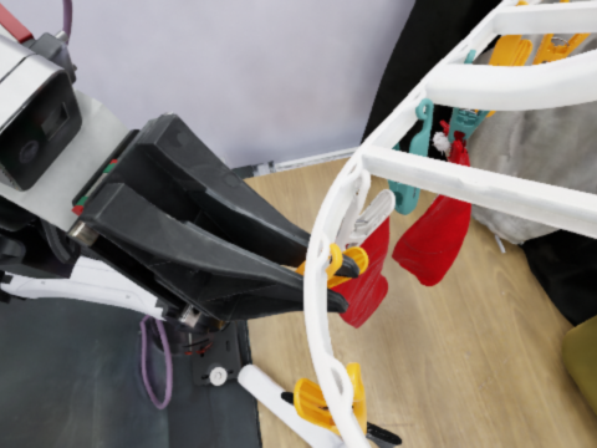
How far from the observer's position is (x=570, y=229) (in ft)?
0.488

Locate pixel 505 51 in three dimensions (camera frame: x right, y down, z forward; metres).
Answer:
(0.150, -0.125, 0.274)

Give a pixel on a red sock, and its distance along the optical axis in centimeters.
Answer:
(428,240), 39.7 centimeters

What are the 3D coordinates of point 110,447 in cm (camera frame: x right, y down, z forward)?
(-26.4, 31.3, 52.7)

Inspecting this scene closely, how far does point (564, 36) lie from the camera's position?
365 mm

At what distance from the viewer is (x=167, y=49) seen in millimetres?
493

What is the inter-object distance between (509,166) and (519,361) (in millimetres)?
270

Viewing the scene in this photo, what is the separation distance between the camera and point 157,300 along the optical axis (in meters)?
0.447

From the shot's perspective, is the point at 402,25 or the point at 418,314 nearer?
the point at 402,25

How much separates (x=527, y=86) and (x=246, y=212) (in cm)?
15.6

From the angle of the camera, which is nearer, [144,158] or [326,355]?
[326,355]

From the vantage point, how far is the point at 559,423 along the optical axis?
0.491 m

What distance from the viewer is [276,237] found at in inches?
7.66

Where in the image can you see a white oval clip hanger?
(513,81)

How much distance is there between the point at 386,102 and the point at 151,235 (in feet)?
1.460

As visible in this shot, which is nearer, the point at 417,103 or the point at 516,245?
the point at 417,103

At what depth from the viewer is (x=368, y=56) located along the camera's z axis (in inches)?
22.00

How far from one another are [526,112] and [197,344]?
52.6 cm

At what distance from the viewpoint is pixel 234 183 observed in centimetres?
19.2
